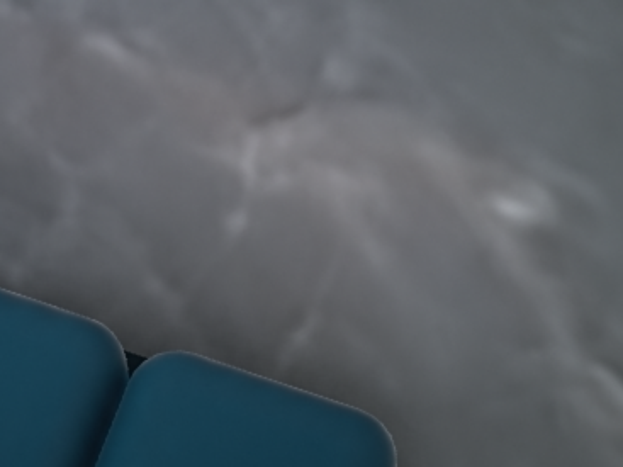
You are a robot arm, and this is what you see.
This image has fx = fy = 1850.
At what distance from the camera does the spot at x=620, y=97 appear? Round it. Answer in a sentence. The camera is 0.21 m from the spot at x=620, y=97.
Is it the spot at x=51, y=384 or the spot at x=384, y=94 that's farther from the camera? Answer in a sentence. My answer is the spot at x=384, y=94.
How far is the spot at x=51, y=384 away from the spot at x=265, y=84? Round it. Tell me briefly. Roughly 0.05 m in a straight line.
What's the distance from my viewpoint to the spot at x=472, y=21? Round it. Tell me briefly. 0.22 m, roughly.
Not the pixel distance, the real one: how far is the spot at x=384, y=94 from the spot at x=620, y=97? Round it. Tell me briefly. ~0.03 m
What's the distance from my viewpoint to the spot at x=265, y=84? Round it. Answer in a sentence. The spot at x=265, y=84 sits about 0.21 m away.
